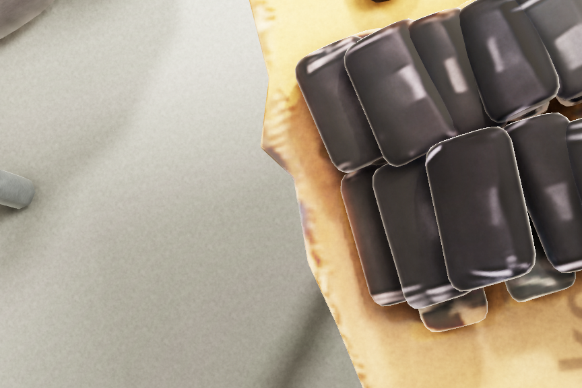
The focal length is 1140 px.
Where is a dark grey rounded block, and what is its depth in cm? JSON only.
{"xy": [388, 50], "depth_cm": 61.2}
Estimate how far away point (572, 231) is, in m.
0.590
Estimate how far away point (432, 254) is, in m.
0.600
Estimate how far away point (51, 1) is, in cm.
101.0
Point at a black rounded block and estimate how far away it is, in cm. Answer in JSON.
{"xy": [502, 69], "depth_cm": 59.5}
